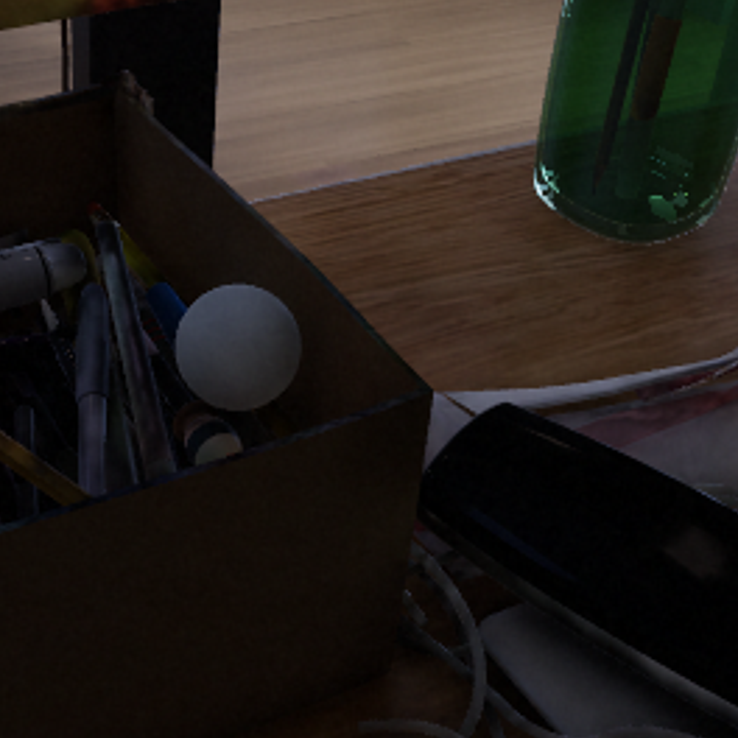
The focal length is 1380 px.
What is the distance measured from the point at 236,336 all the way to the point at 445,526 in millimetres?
105

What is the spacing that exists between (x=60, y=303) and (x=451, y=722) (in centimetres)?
24.8

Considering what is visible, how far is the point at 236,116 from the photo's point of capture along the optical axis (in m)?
2.422

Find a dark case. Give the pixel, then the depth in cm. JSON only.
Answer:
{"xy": [661, 557], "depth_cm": 44.1}

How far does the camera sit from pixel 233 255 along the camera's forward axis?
471 mm

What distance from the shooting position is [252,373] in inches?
16.50

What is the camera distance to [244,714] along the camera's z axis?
0.414 meters

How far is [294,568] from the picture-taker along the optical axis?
386 mm

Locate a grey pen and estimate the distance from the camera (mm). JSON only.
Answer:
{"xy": [146, 415], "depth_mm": 432}

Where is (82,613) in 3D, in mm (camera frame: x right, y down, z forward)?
(-74, 63, 350)

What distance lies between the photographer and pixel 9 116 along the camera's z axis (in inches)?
20.09

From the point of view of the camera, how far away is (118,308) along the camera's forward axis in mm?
460

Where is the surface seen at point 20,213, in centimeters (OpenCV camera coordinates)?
(-13.8, -6.1, 53.7)

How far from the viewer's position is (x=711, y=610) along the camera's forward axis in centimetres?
42.7
